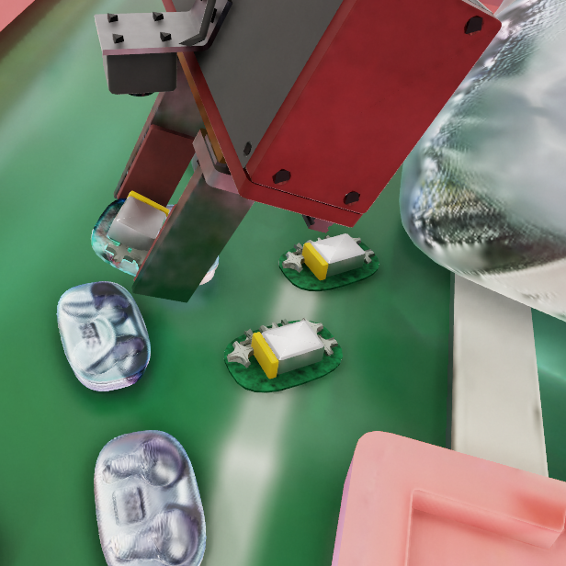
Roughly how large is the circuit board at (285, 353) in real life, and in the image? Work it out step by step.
True span ≈ 5.3 cm
Opposite edges: (228, 370), (336, 339)
Span in pixels = √((336 − 228)² + (370 − 339)²) = 112 px
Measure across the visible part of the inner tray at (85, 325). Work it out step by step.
True span ≈ 3.6 cm
Opposite edges: (62, 346), (144, 325)
Span in pixels = √((144 − 62)² + (346 − 325)²) = 85 px
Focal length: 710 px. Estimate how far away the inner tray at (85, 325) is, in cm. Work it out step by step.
Distance = focal length × true span ÷ span in pixels = 710 × 3.6 ÷ 85 = 30.1 cm
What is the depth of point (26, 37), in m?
0.55
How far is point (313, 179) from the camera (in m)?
0.20
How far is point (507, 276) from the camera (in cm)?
30.7
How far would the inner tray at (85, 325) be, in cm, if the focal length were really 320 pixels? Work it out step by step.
Distance = focal length × true span ÷ span in pixels = 320 × 3.6 ÷ 85 = 13.6 cm
